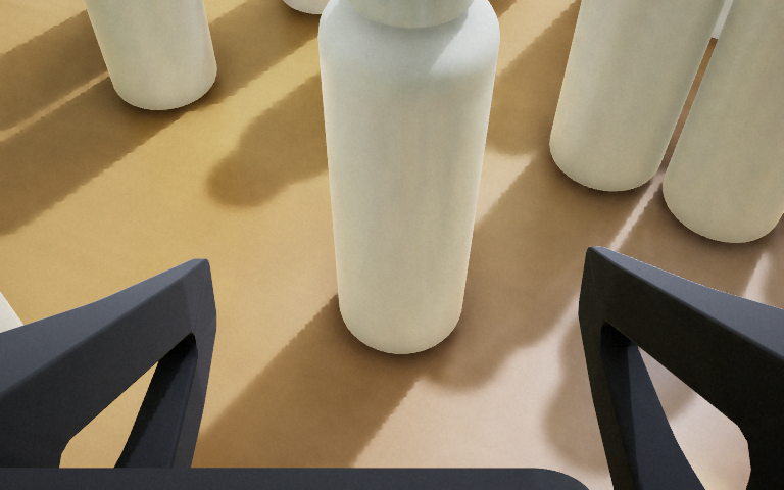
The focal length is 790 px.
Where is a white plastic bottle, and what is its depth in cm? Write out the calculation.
Location: (419, 219)
Endpoints: (328, 177), (480, 177)
Span in pixels = 480 − 328 = 152 px
True span ≈ 3.5 cm
Depth = focal length × true span / span in pixels = 790 × 3.5 / 152 = 18.2 cm
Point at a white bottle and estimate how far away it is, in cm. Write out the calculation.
Location: (665, 51)
Endpoints: (564, 72), (685, 100)
Span in pixels = √((685 − 564)² + (100 − 72)²) = 124 px
True span ≈ 3.7 cm
Depth = focal length × true span / span in pixels = 790 × 3.7 / 124 = 23.6 cm
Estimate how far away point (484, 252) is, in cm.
24.7
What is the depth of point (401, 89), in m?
0.15
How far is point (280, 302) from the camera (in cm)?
23.5
